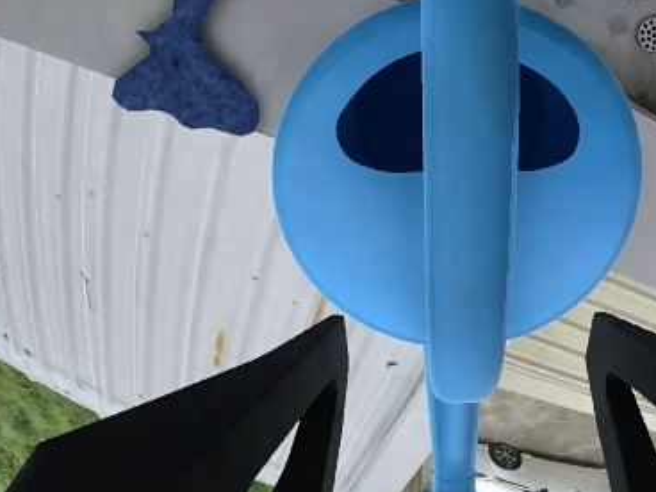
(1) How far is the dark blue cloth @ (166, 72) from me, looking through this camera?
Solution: roughly 28.5 cm
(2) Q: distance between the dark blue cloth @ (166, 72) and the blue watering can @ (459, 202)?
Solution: roughly 23.9 cm
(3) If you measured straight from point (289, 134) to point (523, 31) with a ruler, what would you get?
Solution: roughly 8.0 cm
